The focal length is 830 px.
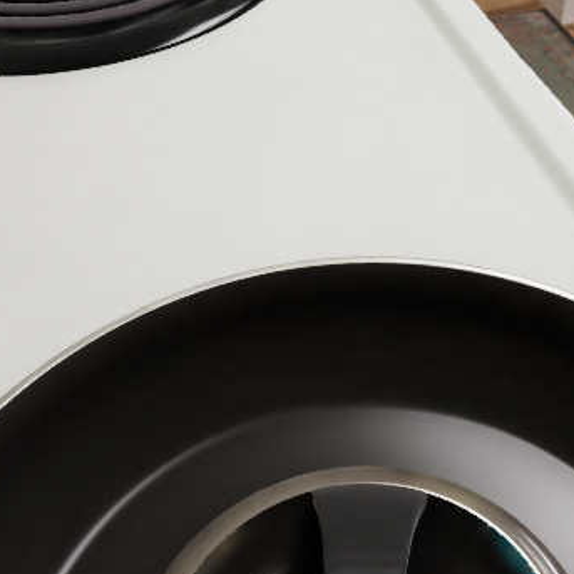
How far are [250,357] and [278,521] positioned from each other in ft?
0.193

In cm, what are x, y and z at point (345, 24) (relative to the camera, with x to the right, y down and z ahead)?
(2.8, -11.8, 39.5)

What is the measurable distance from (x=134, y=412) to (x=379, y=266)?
0.240ft

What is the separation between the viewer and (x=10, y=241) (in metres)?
0.308

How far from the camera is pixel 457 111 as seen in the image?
344mm

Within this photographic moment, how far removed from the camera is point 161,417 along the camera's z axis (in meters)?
0.221

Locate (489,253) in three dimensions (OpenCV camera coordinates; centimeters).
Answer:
(7.0, -1.2, 28.6)

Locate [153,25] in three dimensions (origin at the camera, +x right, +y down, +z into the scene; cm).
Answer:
(-5.8, -11.4, 39.3)

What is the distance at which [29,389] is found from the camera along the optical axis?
0.199m

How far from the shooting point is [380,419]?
0.226 metres

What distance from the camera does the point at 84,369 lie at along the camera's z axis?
0.207 m

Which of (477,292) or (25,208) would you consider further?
(25,208)

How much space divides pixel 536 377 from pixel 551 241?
86 mm

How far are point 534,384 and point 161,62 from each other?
0.237 meters

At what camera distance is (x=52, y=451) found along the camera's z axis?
20.6cm

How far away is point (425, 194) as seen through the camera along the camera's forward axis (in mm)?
309

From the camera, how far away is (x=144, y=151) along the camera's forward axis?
33.9cm

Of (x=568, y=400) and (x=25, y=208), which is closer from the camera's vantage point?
(x=568, y=400)

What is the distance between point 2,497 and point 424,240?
0.532 feet

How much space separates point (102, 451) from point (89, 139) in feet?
0.552
